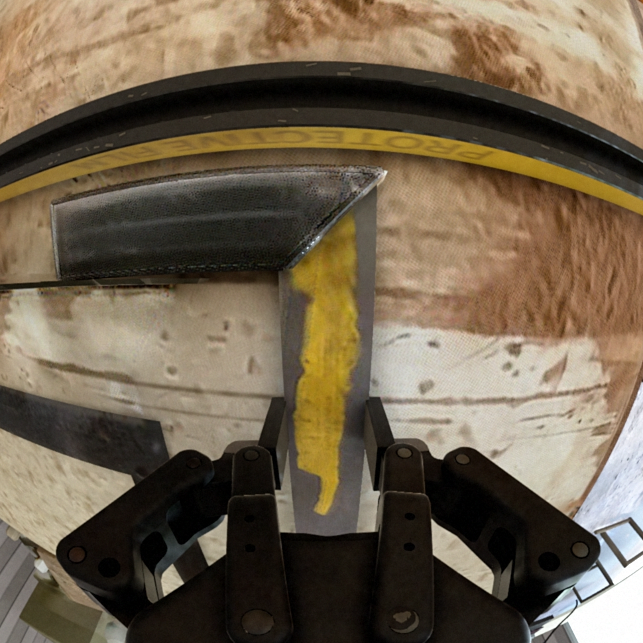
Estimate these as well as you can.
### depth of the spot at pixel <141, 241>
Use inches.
4.2

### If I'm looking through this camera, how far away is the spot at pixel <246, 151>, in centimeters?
12.5

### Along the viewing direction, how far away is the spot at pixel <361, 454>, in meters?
0.140

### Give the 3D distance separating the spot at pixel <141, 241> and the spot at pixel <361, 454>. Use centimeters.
13.2

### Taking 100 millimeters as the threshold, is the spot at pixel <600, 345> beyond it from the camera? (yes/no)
yes

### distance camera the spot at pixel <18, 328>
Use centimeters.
15.4

